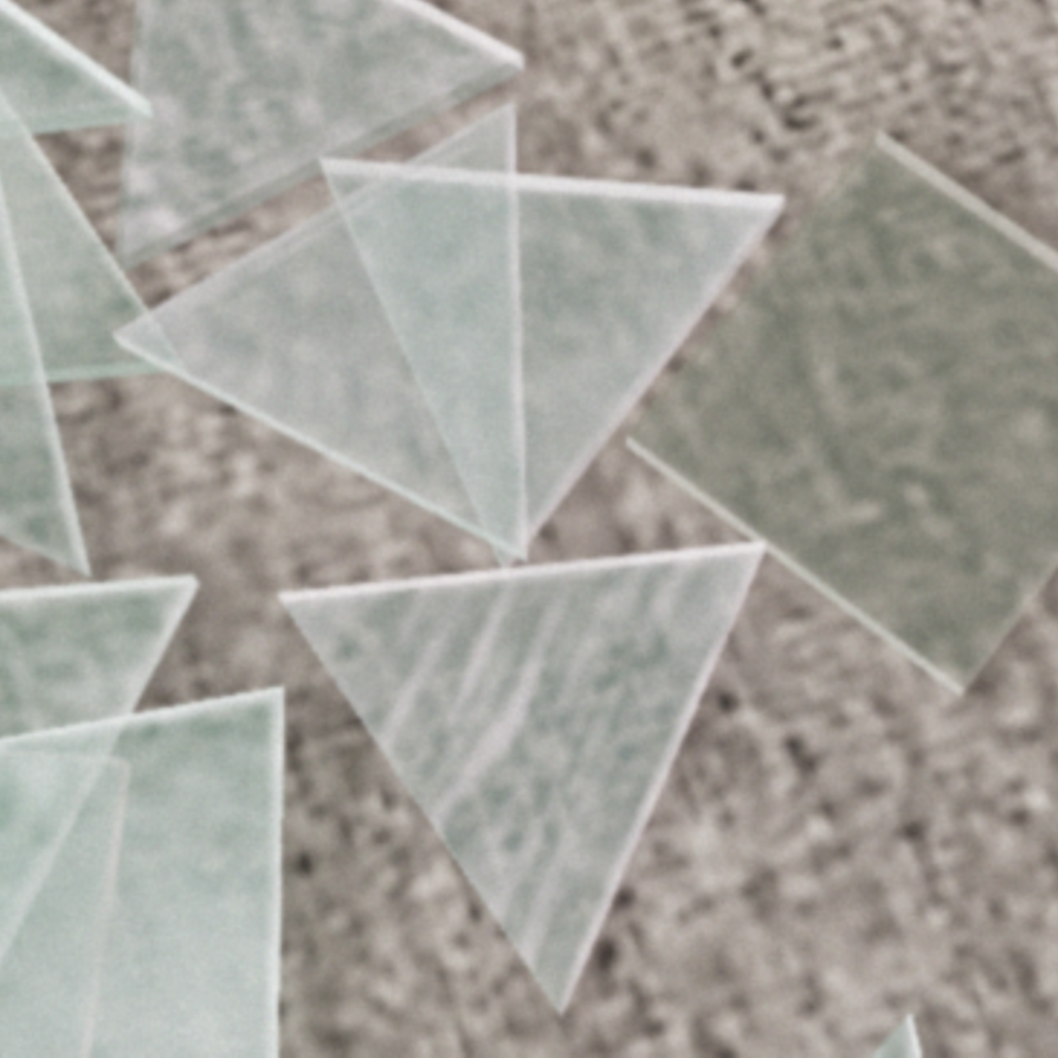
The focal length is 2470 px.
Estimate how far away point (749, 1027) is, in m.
0.273
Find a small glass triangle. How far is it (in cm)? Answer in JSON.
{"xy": [331, 360], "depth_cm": 29.5}
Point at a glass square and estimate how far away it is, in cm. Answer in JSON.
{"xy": [934, 355], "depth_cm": 29.5}
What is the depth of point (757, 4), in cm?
32.0
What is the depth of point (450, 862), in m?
0.282
